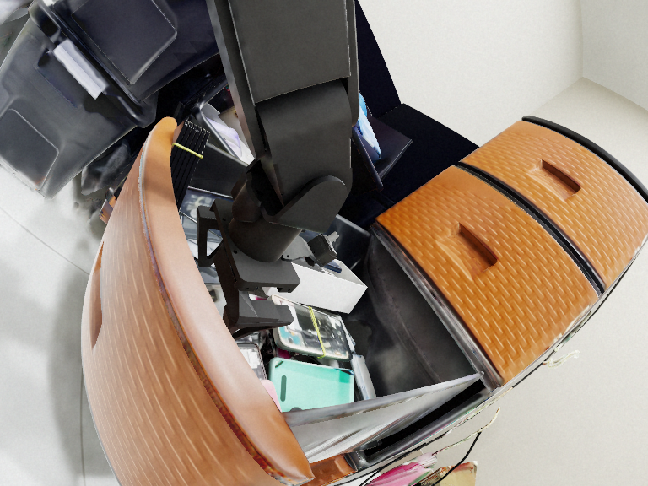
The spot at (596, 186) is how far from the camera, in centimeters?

40.9

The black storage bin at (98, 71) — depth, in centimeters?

30.3

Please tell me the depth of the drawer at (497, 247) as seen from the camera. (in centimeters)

44.9

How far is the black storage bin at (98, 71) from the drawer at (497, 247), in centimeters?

66.2

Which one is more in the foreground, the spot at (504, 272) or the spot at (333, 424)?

spot at (333, 424)

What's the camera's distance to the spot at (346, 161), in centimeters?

21.9

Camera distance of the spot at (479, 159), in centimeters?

58.9

